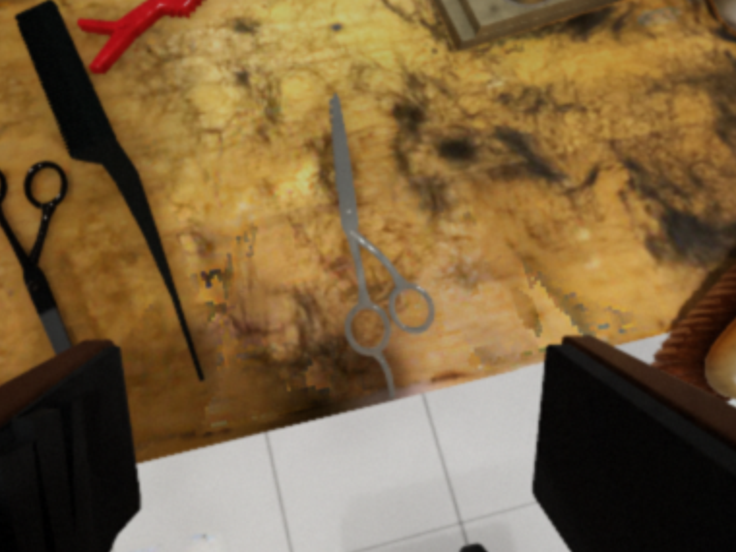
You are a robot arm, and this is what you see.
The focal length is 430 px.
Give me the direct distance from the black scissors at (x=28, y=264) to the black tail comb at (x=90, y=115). I get 0.087 meters.
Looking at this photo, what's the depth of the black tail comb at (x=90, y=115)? 0.223 meters or so.
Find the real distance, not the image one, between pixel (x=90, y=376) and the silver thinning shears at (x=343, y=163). Best guess: 0.194 meters.
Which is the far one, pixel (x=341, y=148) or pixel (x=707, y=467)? Pixel (x=341, y=148), by depth.
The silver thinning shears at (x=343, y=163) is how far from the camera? It's roughly 0.229 meters from the lens.
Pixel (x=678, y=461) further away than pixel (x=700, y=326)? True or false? False.
